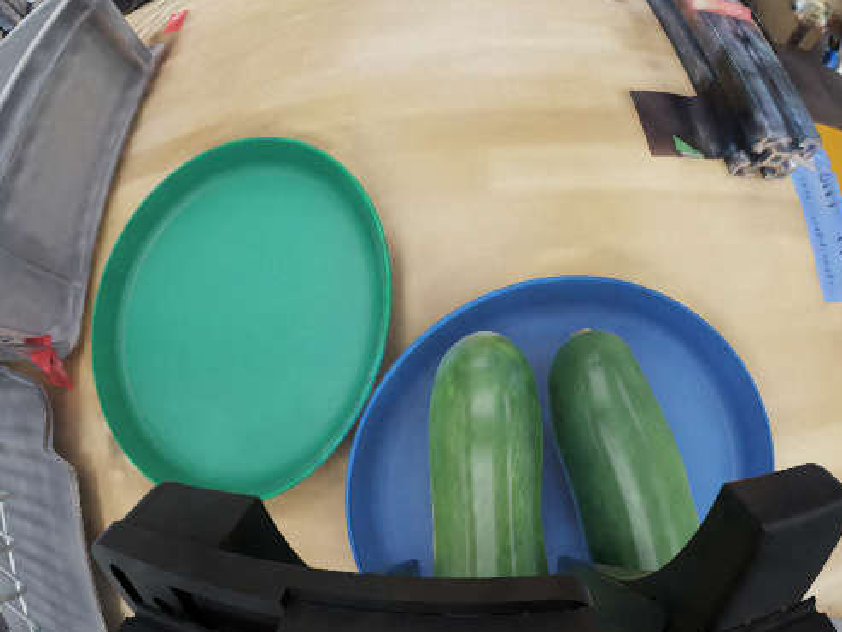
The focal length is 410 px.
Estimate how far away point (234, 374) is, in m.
0.18
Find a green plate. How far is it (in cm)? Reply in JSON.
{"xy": [275, 347], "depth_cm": 17.8}
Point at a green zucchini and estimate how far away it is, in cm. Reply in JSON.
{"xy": [595, 386], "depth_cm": 13.3}
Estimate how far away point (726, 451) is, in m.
0.16
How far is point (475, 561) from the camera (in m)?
0.12
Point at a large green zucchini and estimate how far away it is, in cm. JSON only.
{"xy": [475, 436], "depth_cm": 12.7}
